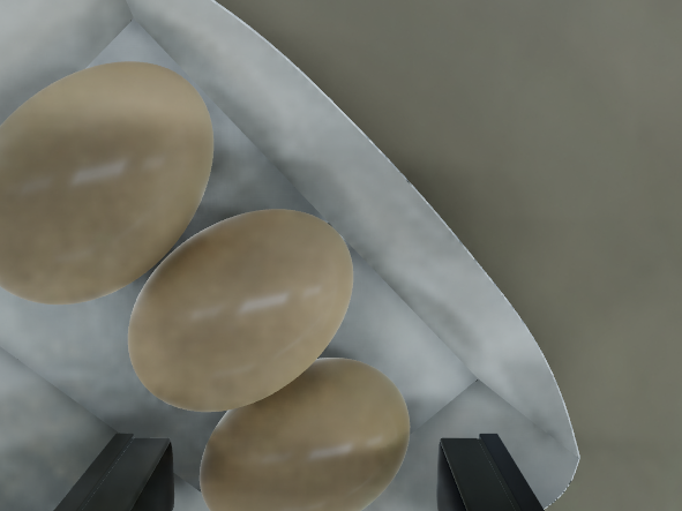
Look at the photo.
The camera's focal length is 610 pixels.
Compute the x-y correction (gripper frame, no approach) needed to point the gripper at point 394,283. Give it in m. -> 0.024 meters right, then 0.045 meters up.
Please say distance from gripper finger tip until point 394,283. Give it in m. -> Approximately 0.052 meters.
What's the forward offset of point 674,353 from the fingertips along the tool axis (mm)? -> Approximately 34 millimeters.
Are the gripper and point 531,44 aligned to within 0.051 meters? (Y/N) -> N.
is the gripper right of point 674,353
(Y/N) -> N.
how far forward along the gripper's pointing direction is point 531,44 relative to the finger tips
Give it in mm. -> Approximately 5 millimeters.
